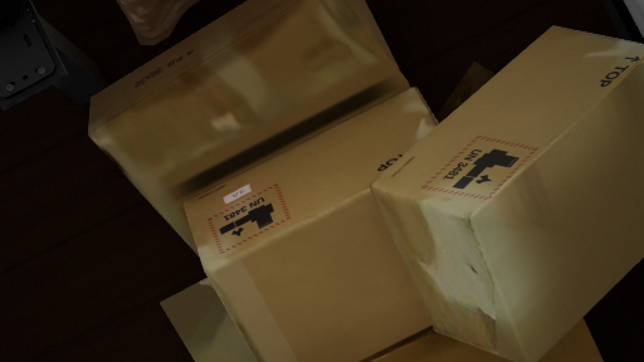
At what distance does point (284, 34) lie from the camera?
2227 millimetres

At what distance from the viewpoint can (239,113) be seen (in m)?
2.266

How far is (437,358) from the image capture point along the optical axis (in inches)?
87.36

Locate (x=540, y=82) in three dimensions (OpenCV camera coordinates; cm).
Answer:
(24.1, -10.9, 213.3)

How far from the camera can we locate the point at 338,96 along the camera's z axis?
228.5 centimetres

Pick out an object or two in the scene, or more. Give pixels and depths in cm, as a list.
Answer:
- cardboard box (570, 191): 206.3 cm

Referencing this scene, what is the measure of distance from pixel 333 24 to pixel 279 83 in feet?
0.311

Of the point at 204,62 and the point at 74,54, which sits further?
the point at 74,54

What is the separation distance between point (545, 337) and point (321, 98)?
0.409 metres

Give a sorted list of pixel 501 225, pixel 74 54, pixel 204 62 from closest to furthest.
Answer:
pixel 501 225 → pixel 204 62 → pixel 74 54

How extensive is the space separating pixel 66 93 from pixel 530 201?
0.703 metres

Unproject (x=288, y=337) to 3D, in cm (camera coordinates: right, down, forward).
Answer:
(-3.8, 18.1, 223.3)

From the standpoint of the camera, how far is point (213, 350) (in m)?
2.431

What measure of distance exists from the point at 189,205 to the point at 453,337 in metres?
0.361

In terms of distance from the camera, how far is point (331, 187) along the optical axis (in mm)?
2194

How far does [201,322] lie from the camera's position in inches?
95.97

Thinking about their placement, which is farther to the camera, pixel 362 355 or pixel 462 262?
pixel 362 355

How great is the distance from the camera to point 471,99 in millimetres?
2155
